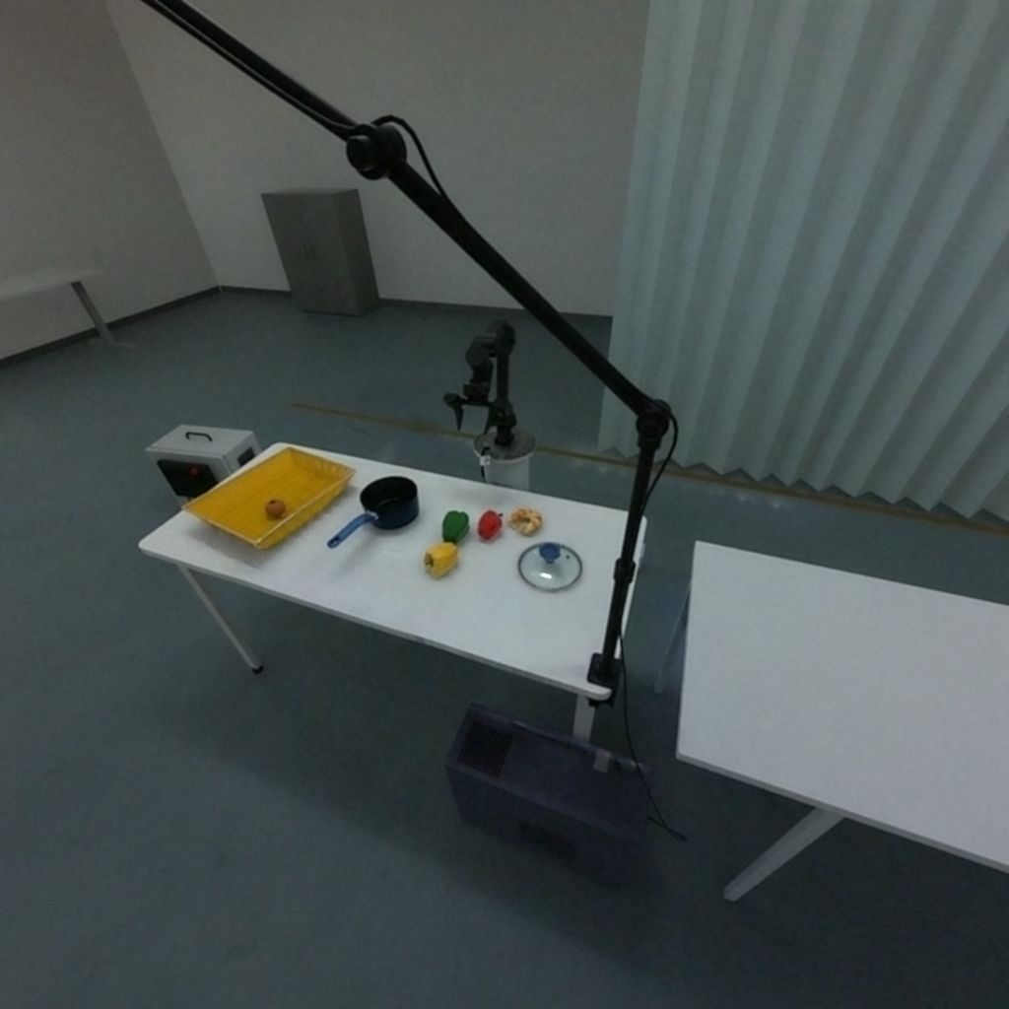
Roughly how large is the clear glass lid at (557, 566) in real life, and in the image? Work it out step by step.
Actual size ≈ 17.2 cm
Edges: (517, 566), (582, 566)
Apparent size = 582 - 517 = 65 px
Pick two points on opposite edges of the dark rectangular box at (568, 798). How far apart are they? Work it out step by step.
Actual size ≈ 49.7 cm
Edges: (451, 747), (646, 833)
Apparent size = √((646 - 451)² + (833 - 747)²) = 213 px
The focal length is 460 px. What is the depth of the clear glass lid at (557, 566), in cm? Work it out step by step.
Depth = focal length · actual size / apparent size = 460 · 17.2 / 65 = 121.7 cm
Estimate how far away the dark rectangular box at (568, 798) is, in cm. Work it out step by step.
Depth = focal length · actual size / apparent size = 460 · 49.7 / 213 = 107.3 cm
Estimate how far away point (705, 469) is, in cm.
280.2
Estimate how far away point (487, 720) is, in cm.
124.9
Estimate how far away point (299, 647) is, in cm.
193.5
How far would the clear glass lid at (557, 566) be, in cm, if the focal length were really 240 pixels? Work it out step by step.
Depth = focal length · actual size / apparent size = 240 · 17.2 / 65 = 63.5 cm
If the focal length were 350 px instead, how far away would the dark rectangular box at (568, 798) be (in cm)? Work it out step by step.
Depth = focal length · actual size / apparent size = 350 · 49.7 / 213 = 81.7 cm
